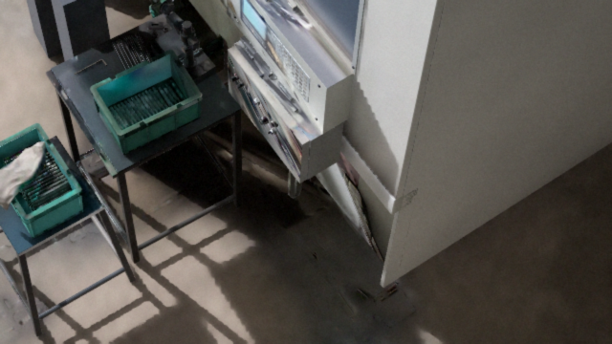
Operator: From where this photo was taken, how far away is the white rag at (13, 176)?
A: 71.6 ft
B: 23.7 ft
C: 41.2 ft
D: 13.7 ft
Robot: D
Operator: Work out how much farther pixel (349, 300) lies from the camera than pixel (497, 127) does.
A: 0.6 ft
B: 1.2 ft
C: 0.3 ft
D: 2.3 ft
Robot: D
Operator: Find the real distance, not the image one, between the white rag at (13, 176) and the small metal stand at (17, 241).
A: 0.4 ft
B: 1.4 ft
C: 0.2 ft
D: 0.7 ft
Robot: D
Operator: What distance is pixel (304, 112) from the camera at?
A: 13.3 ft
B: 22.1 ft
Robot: A
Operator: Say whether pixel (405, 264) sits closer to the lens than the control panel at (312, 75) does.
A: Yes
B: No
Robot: B
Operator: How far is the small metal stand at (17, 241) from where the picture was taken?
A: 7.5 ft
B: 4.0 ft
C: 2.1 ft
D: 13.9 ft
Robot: D
